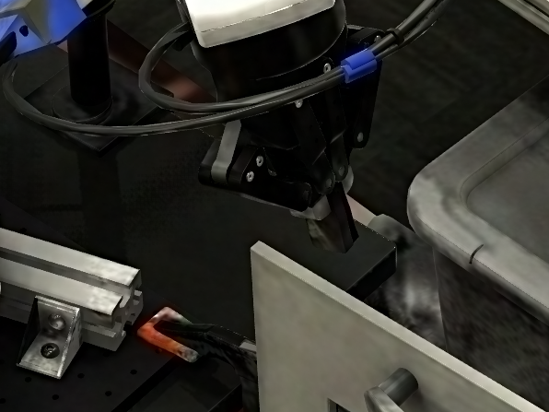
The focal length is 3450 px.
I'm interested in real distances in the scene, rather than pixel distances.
* **Euclidean distance point (x=276, y=291) to point (x=516, y=343):** 134 centimeters
* **Euclidean distance point (x=480, y=339) to point (x=371, y=362):** 140 centimeters
* **Euclidean distance point (x=75, y=317) to point (x=336, y=88):** 73 centimeters
* **which farther point (x=430, y=390) or point (x=516, y=343):** Point (x=516, y=343)
